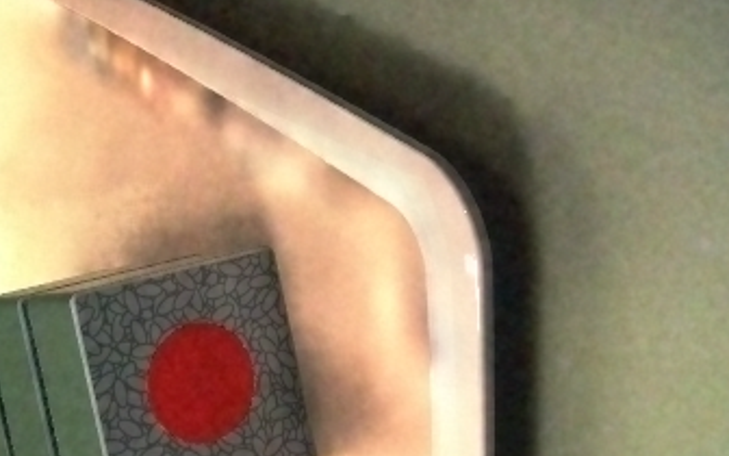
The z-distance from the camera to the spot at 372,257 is 16 cm.
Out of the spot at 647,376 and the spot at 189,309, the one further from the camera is the spot at 189,309.
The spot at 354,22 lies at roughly 16 cm from the camera.
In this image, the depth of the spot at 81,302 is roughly 17 cm.
